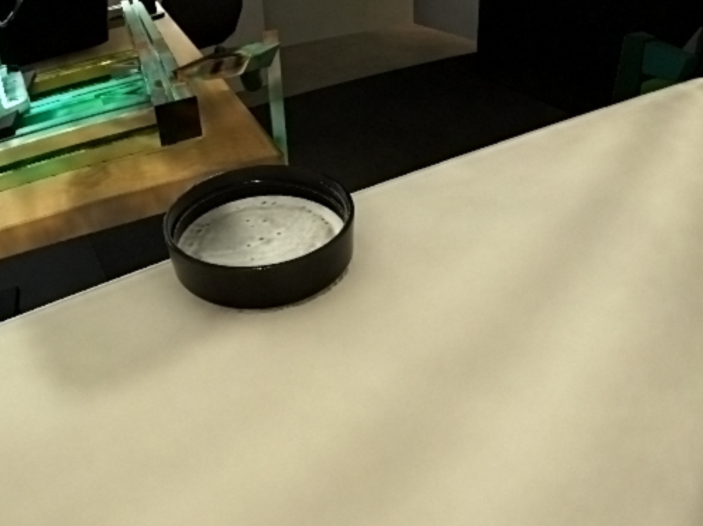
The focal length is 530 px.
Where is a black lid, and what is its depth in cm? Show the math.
Location: (307, 244)
Edges: (165, 237), (353, 237)
Size in the image = 353 - 165 = 188 px
Real size ~ 4.9 cm
Distance = focal length * real size / size in the image = 530 * 4.9 / 188 = 13.8 cm
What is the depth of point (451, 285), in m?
0.128
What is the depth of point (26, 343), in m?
0.115
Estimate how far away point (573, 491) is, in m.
0.079
